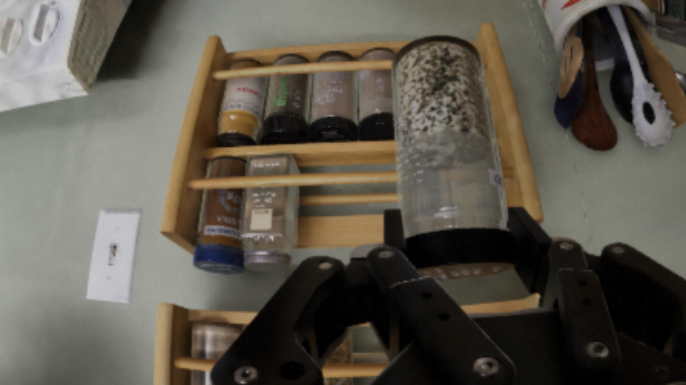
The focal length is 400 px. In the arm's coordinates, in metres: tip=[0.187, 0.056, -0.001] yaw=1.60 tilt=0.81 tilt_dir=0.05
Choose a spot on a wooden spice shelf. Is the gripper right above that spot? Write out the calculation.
Wooden spice shelf: pixel (206, 88)
Going straight down, the gripper lands at: (444, 157)
Gap right in the image ~ -0.202 m
Gap up in the image ~ -0.138 m, ignoring height (the point only appears above the landing spot because of the viewpoint)
Image right, in the arm's axes = (cos(yaw), sin(yaw)) = (cos(1.60), sin(1.60)) = (-0.029, 1.000)
Image up, in the arm's axes = (-sin(yaw), cos(yaw)) = (-1.000, -0.029)
Move = gap right * image right + gap up * image up = -0.202 * (-0.029, 1.000) + (-0.138) * (-1.000, -0.029) = (0.144, -0.198) m
Target = tip + move = (0.187, 0.056) + (0.144, -0.198) = (0.331, -0.142) m
Length of the move = sqrt(0.144**2 + (-0.198)**2) = 0.245 m
Lined up (within 0.02 m)? 0.245 >= 0.02, so no
